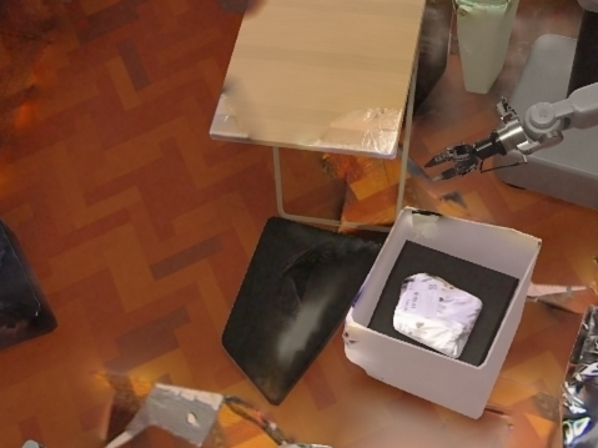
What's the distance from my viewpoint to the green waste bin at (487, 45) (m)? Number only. 2.92
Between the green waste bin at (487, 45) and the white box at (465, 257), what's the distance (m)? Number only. 0.73
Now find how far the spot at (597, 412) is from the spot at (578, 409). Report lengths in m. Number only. 0.05
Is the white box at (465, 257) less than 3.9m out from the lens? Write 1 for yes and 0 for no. 1
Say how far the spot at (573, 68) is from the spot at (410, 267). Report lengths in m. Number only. 0.76
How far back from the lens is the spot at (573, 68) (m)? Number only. 2.66
